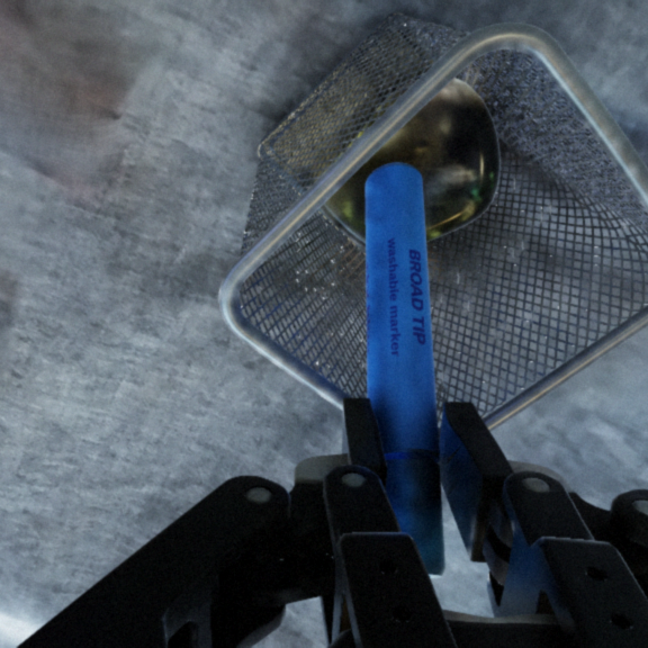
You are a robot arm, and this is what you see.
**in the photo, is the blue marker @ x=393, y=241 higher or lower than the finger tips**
Higher.

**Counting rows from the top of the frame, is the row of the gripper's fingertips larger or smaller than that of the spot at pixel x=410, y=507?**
Smaller.

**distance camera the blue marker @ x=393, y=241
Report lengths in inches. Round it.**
7 in.

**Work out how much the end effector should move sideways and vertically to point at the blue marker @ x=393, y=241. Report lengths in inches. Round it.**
Left by 0 in and up by 2 in.

